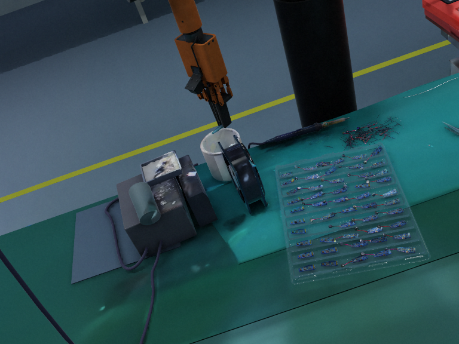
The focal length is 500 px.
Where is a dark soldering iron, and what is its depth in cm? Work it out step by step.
Location: (305, 129)
Endpoints: (270, 142), (345, 117)
Size in pixels = √((345 − 270)² + (142 − 117)²) = 79 px
Actual size ≈ 17.6 cm
Distance from the camera = focal length × actual size ÷ size in pixels = 500 × 17.6 ÷ 79 = 111.4 cm
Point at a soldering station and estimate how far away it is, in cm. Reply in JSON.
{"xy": [158, 217], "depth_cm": 90.9}
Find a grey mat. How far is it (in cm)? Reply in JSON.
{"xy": [87, 250], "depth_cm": 103.9}
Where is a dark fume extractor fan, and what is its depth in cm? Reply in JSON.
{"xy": [242, 181], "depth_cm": 93.4}
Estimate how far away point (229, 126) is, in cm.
255.3
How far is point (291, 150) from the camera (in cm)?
109.8
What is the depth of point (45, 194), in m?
2.553
